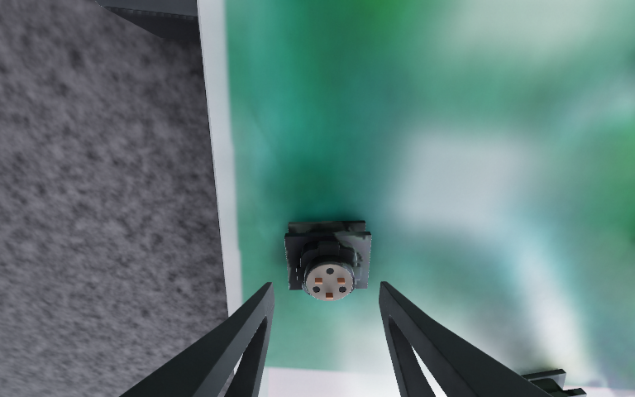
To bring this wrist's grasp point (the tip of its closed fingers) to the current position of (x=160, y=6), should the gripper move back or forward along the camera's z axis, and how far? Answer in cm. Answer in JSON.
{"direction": "forward", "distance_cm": 40.3}

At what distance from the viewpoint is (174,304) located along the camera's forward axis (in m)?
1.180

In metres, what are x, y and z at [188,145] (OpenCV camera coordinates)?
(-0.546, -0.225, 0.862)

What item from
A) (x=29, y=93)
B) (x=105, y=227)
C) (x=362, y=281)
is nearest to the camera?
(x=362, y=281)

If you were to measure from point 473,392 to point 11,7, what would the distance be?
1441 mm

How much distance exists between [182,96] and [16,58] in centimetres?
59.2

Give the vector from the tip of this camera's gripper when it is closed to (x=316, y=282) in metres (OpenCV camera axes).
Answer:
(-0.005, -0.003, 0.004)

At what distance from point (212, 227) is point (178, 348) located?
958 millimetres

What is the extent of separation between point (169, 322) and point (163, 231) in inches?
25.09

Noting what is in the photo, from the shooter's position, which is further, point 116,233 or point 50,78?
point 116,233

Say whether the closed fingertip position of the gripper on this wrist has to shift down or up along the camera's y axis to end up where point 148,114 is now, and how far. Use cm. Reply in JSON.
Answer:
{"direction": "up", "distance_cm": 38.4}

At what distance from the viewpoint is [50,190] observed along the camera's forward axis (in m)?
0.934

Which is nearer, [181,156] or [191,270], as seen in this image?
[181,156]

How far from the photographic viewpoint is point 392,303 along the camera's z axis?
85 mm

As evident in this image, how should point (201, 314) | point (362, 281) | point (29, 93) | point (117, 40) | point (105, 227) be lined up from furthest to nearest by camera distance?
point (201, 314) → point (105, 227) → point (29, 93) → point (117, 40) → point (362, 281)

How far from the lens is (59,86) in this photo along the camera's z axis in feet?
2.573

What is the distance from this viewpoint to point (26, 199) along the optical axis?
95.0cm

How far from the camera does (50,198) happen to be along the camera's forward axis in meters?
0.947

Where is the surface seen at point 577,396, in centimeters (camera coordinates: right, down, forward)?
(22.6, 17.2, 17.8)

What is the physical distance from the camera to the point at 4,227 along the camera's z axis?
1.001 meters

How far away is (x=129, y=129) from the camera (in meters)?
0.840

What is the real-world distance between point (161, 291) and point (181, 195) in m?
0.623

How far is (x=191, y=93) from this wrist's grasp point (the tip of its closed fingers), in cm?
96.1

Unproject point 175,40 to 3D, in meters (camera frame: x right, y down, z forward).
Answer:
(-0.509, -0.565, 0.733)

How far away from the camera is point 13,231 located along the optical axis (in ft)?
3.316

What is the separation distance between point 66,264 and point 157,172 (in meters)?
0.792

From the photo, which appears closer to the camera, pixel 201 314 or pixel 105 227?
pixel 105 227
